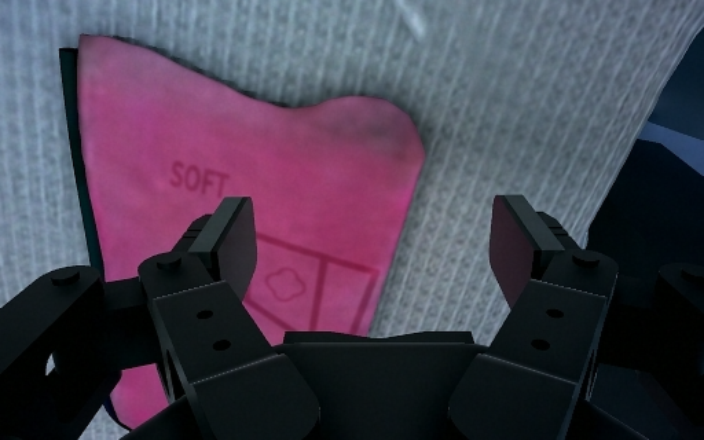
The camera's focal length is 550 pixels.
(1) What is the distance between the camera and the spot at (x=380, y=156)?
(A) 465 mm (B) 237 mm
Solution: B
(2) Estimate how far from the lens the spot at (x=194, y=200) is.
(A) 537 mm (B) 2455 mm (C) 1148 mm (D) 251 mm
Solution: D
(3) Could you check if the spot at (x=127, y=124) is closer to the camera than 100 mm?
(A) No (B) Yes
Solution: A
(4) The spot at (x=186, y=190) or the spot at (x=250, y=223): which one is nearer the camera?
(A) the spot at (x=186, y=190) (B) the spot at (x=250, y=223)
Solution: B
